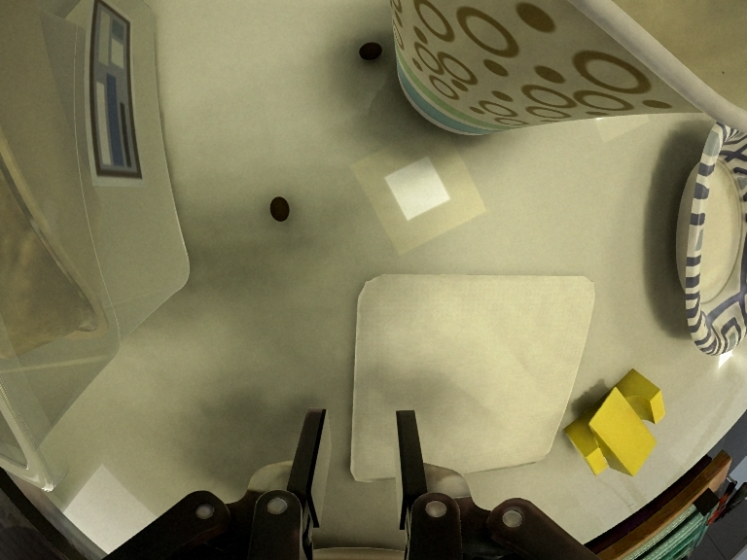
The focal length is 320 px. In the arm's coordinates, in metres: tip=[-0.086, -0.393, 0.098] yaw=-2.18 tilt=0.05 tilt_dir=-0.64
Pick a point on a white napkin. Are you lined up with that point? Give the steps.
White napkin: pixel (462, 374)
Going straight down, the gripper lands at: (364, 371)
Offset right in the image ≈ 0.049 m
Offset up in the image ≈ -0.004 m
Image right, in the arm's axes = (cos(yaw), sin(yaw)) = (cos(-2.18), sin(-2.18)) = (-0.572, -0.820)
Image up, in the arm's axes = (-sin(yaw), cos(yaw)) = (0.820, -0.572)
Move = offset right * image right + offset up * image up = 0.049 * (-0.572, -0.820) + (-0.004) * (0.820, -0.572) = (-0.031, -0.038) m
New position = tip + move = (-0.086, -0.393) + (-0.031, -0.038) = (-0.117, -0.431) m
Distance to move = sqrt((-0.031)^2 + (-0.038)^2) = 0.049 m
Lined up (within 0.02 m)? 0.049 >= 0.02, so no
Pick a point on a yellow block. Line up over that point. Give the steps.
Yellow block: pixel (620, 441)
Going straight down, the gripper lands at: (364, 371)
Offset right in the image ≈ 0.150 m
Offset up in the image ≈ -0.045 m
Image right, in the arm's axes = (cos(yaw), sin(yaw)) = (cos(-2.18), sin(-2.18)) = (-0.572, -0.820)
Image up, in the arm's axes = (-sin(yaw), cos(yaw)) = (0.820, -0.572)
Move = offset right * image right + offset up * image up = 0.150 * (-0.572, -0.820) + (-0.045) * (0.820, -0.572) = (-0.123, -0.097) m
New position = tip + move = (-0.086, -0.393) + (-0.123, -0.097) = (-0.209, -0.490) m
Distance to move = sqrt((-0.123)^2 + (-0.097)^2) = 0.157 m
Lined up before the move (within 0.02 m)? 0.157 >= 0.02, so no
